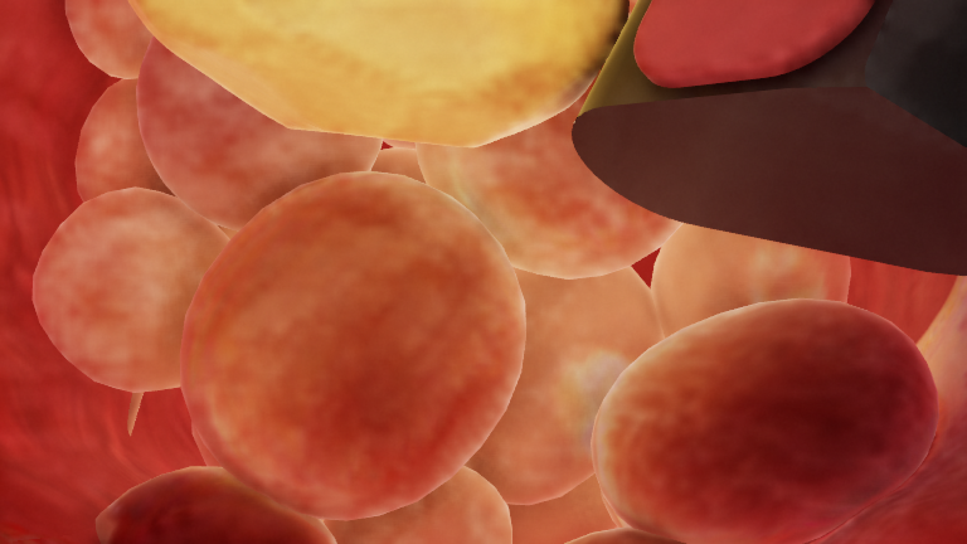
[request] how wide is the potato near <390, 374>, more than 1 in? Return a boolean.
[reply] true
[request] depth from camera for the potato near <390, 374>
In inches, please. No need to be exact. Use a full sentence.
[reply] The image puts the potato near <390, 374> at a depth of 7 in.
